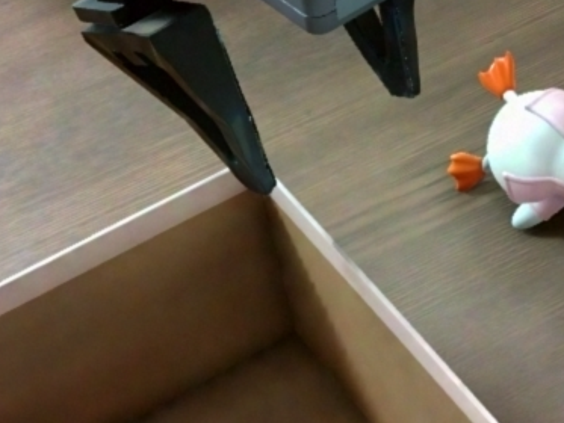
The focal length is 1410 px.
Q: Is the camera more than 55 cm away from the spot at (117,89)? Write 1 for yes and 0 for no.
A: 1
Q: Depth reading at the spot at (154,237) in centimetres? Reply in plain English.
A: The camera sees the spot at (154,237) at a depth of 54.2 cm.
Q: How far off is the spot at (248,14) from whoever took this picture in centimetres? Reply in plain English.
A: The depth of the spot at (248,14) is 79.1 cm.
